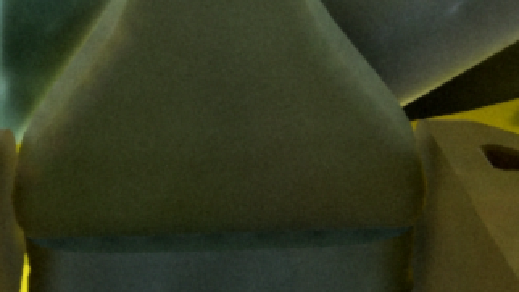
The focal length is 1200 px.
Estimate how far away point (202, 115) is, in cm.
10.1
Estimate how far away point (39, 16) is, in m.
0.14
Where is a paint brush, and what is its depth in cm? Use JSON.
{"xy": [184, 223], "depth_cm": 11.0}
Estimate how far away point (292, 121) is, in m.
0.10
